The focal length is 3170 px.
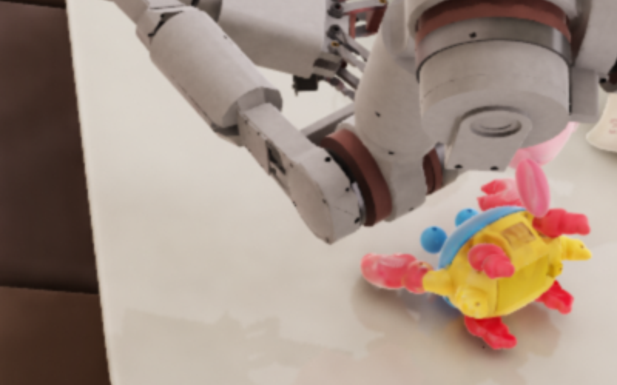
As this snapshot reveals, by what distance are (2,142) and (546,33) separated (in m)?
1.367

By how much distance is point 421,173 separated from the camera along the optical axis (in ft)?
7.106

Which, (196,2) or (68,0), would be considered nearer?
(196,2)

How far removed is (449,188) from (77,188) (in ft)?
1.767

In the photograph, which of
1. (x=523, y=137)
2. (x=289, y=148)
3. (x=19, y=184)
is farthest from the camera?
(x=19, y=184)

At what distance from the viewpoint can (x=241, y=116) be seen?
2.211 meters

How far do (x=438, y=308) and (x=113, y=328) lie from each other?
0.273m

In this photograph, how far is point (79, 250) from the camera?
297.1 centimetres

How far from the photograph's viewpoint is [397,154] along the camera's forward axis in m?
2.108

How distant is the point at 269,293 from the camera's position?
2.459 meters

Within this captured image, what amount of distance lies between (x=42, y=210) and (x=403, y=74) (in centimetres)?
105.4

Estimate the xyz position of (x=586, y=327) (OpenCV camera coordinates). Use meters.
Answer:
(0.222, 0.107, 2.522)

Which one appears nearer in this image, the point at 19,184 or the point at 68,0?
the point at 68,0

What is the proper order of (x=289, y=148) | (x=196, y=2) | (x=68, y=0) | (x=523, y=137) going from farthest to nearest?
(x=68, y=0), (x=196, y=2), (x=289, y=148), (x=523, y=137)

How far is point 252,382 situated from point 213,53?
27.7 cm

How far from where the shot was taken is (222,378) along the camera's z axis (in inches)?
93.30

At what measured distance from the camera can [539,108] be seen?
5.805 ft

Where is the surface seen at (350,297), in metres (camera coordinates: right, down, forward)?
(0.033, 0.083, 2.479)

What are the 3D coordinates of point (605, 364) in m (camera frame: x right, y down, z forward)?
(0.233, 0.135, 2.492)

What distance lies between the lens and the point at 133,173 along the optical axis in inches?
99.78

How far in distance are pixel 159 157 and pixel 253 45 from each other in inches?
8.01

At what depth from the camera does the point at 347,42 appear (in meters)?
2.406
